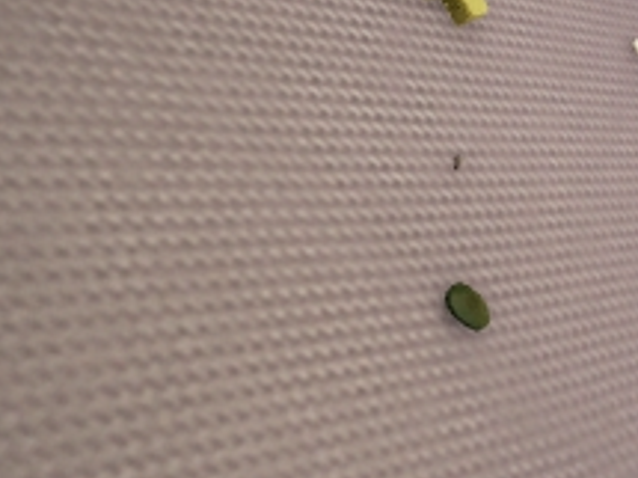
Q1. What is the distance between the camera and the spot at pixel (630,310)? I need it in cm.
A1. 59.3

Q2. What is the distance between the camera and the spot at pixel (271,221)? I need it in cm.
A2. 44.4

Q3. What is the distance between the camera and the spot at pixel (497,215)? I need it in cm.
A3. 54.1

